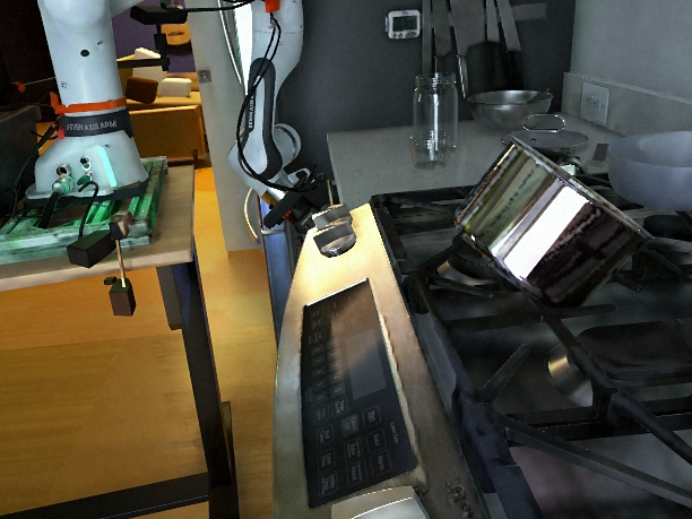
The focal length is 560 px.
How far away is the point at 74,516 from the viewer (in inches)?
54.00

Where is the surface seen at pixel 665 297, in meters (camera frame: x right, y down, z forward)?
(0.371, 0.044, 0.672)

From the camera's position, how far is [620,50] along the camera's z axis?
124.7 cm

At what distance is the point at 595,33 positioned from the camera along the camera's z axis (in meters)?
1.342

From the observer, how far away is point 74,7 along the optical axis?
2.822 ft

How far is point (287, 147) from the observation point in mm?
1252

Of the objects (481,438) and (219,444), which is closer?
(481,438)

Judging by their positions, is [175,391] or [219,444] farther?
[175,391]

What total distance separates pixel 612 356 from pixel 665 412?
3.77 inches

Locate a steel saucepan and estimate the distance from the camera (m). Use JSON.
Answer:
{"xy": [590, 241], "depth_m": 0.487}

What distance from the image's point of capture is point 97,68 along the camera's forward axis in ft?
3.169

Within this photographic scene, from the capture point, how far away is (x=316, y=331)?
610 mm

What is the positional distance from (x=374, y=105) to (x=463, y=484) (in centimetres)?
122.9

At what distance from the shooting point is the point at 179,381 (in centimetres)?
202.3

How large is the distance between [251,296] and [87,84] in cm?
167.5

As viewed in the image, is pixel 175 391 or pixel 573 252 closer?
pixel 573 252

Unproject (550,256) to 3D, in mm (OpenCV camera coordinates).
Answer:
(177, -3, 496)

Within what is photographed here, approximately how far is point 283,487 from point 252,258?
257.9 centimetres

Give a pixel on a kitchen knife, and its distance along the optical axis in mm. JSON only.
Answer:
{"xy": [491, 57], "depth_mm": 1415}
